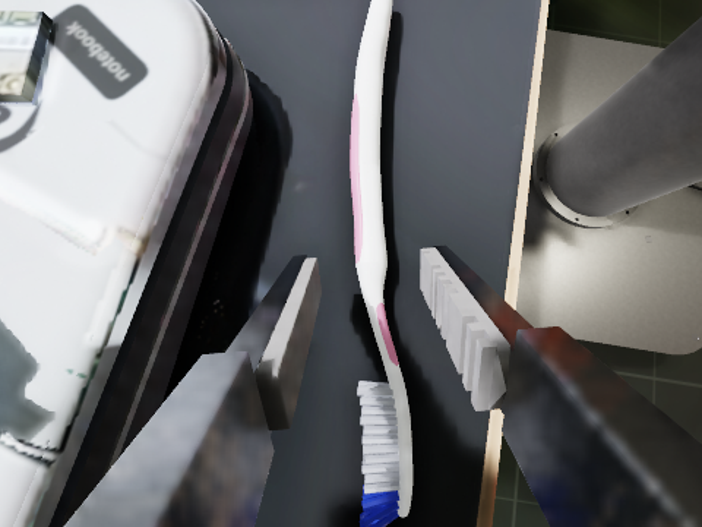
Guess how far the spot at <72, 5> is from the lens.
94 millimeters
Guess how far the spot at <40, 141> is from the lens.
84 millimeters
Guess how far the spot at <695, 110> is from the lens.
259 millimeters
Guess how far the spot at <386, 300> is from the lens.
109 millimeters
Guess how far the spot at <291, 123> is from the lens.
121 millimeters
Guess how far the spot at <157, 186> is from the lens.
82 millimeters
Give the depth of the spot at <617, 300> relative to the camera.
455 millimeters
